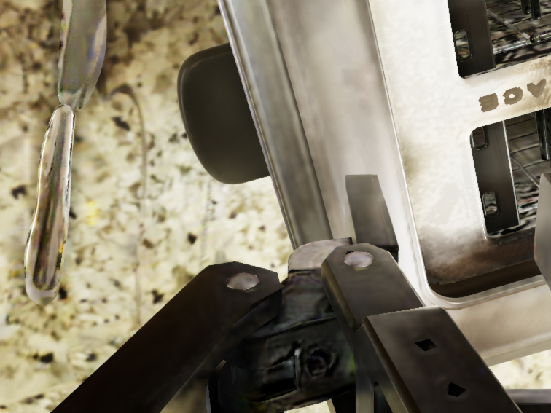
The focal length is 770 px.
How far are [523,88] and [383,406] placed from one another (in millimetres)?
139

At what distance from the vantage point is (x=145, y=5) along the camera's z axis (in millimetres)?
375

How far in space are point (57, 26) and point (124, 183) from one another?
89 millimetres

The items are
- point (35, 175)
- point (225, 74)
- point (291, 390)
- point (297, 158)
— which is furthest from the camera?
point (35, 175)

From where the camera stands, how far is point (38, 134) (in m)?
0.400

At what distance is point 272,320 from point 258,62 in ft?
0.307

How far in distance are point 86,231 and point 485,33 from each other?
27.4 centimetres

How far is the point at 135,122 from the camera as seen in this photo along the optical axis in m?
0.402

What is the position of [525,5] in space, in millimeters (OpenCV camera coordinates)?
(81, -65, 242)

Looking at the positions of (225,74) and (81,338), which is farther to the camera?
(81,338)

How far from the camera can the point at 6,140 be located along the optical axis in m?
0.400

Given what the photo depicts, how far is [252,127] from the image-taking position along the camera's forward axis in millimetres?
259

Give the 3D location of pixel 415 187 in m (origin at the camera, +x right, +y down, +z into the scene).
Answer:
(0.041, -0.006, 0.224)

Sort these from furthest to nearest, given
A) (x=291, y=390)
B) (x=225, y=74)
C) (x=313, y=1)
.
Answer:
1. (x=225, y=74)
2. (x=313, y=1)
3. (x=291, y=390)

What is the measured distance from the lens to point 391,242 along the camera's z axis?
13.1cm

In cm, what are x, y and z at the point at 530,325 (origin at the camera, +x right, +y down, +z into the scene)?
(7.9, 3.7, 23.8)

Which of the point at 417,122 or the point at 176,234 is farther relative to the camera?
the point at 176,234

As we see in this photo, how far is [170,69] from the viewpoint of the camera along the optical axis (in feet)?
1.283

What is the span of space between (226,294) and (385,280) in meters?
0.024

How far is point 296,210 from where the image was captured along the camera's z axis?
8.53 inches

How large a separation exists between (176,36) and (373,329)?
30.9 cm

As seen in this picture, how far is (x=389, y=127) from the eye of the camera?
20.5 cm
